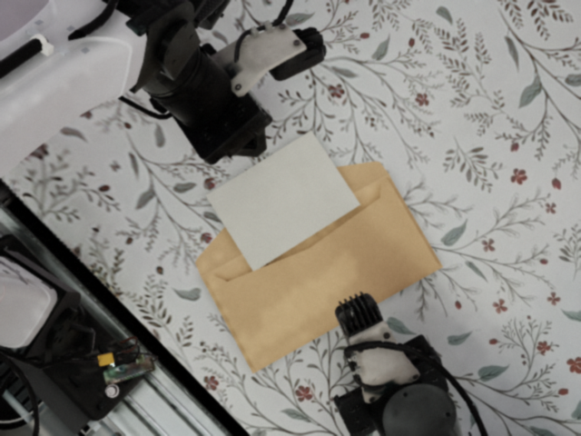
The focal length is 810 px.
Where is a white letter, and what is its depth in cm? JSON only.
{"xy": [309, 201], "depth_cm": 82.9}
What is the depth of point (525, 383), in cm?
80.2
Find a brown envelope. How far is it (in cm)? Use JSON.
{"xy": [371, 254], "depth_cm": 81.8}
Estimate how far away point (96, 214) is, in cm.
83.2
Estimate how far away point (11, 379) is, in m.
0.793
